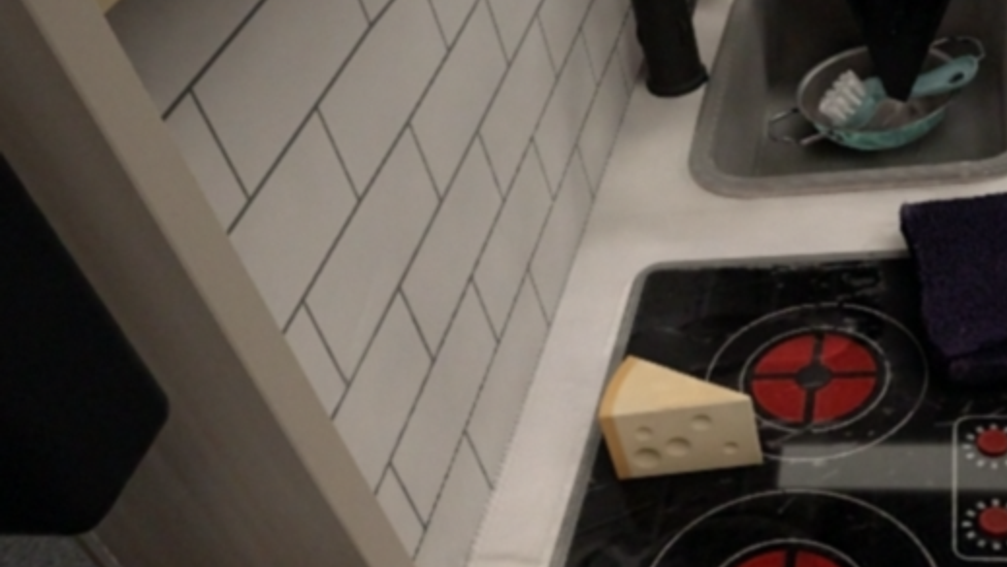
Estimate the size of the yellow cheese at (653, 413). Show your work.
True size: about 5.8 cm
Edges: (599, 420), (752, 403)
Size in the image = sqrt((752 - 599)^2 + (420 - 403)^2) = 154 px
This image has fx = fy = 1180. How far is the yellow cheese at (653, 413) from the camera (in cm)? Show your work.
Distance from the camera = focal length * true size / size in the image = 1180 * 5.8 / 154 = 44.4 cm
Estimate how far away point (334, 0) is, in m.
0.383
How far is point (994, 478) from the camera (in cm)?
43.0
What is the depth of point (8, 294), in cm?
16.7
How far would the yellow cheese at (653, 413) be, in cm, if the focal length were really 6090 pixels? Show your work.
Distance from the camera = focal length * true size / size in the image = 6090 * 5.8 / 154 = 229.4 cm
